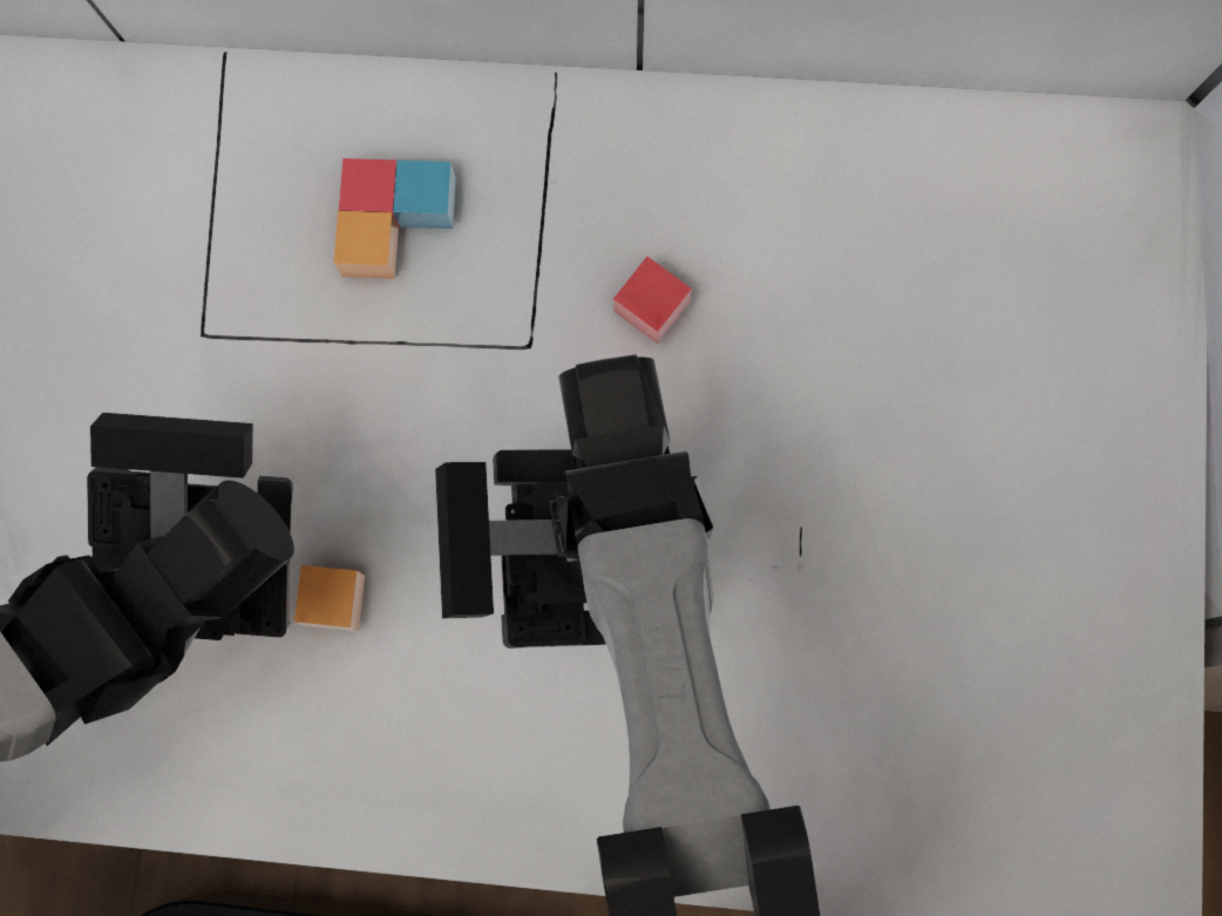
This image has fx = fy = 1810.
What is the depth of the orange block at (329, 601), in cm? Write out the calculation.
Physical size ≈ 4.2 cm
Opposite edges: (326, 627), (333, 567)
Size in pixels = sqrt((333 - 326)^2 + (627 - 567)^2) = 60 px
Distance = focal length * physical size / size in pixels = 1810 * 4.2 / 60 = 126.7 cm
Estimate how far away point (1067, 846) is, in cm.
122.2
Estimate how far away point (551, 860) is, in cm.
124.9
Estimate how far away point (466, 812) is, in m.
1.260
